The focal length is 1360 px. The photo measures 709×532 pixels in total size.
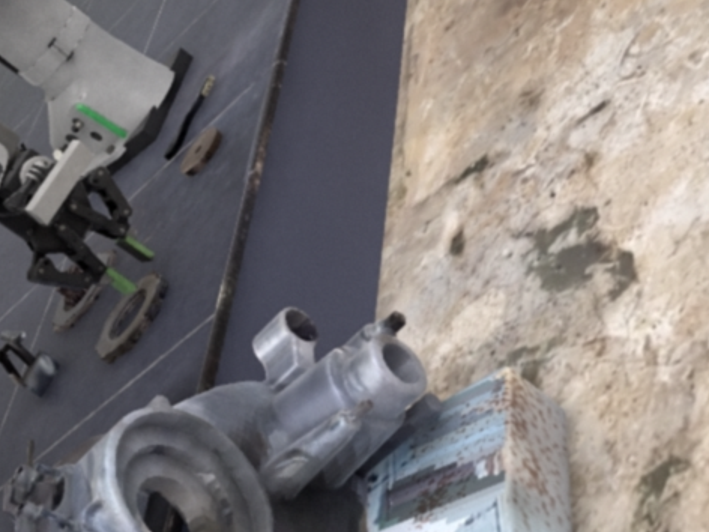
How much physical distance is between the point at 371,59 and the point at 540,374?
0.708 meters

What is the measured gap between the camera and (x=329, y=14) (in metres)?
1.687

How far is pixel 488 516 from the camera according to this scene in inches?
36.31

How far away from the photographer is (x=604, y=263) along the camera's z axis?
3.673ft

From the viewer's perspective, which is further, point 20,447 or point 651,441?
point 20,447

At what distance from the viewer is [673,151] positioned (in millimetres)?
1139

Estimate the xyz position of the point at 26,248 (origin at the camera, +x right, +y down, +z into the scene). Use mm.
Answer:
(-474, -25, 1947)

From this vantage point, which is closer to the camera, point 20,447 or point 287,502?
point 287,502

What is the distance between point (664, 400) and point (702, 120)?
28.2cm

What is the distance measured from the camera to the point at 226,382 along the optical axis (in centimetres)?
116.2

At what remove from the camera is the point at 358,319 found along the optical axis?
136.0 cm

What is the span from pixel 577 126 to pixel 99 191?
48.2 cm

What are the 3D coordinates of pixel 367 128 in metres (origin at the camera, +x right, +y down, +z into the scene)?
(0.015, -0.161, 1.593)

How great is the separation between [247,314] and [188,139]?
45.0 cm

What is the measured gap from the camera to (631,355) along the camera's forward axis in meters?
1.021

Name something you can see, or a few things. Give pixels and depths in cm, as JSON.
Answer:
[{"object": "grey metal mechanism", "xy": [39, 377], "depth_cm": 146.1}, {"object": "clutch plate", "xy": [108, 346], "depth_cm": 135.3}, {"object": "light grey engine housing", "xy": [290, 435], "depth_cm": 99.7}]

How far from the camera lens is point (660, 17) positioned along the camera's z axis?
1289 mm
